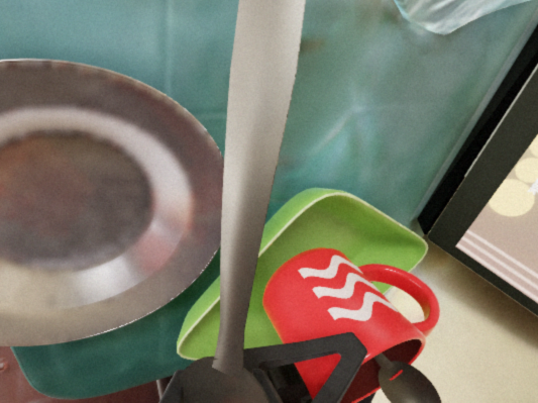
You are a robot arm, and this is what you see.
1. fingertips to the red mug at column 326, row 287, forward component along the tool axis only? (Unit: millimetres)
116 millimetres
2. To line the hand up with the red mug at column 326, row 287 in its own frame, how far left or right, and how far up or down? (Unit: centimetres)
7.5 centimetres right and 5.3 centimetres down
